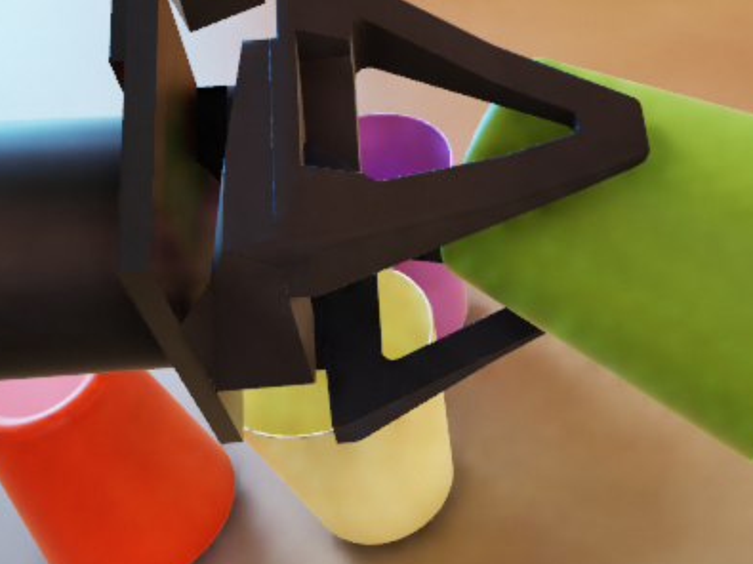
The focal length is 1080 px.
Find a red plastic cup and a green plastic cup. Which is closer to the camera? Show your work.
Red plastic cup: at (117, 503), depth ≈ 38.2 cm
Green plastic cup: at (647, 288), depth ≈ 22.4 cm
Compare the depths: 22.4 < 38.2
Closer: green plastic cup
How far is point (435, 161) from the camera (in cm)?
44.9
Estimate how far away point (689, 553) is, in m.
0.38
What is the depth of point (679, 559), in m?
0.38
